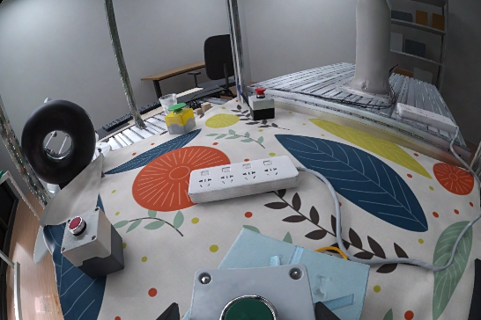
From where this photo was taken, how far away is the red button box at pixel (266,105)?
(A) 24.4 inches (B) 11.0 inches (C) 36.3 inches (D) 16.4 inches
(A)
What is the real-world size of the white power strip at pixel (211,187) at its longest?
(A) 8.6 inches (B) 4.3 inches
(A)
Find the distance between the white power strip at pixel (211,187) and the camera.
(A) 28.2 inches (B) 14.1 inches
(B)
Estimate the real-world distance between the grey power cable at pixel (336,199) and the grey push-button box at pixel (81,240).
(A) 15.6 inches (B) 32.6 inches
(A)
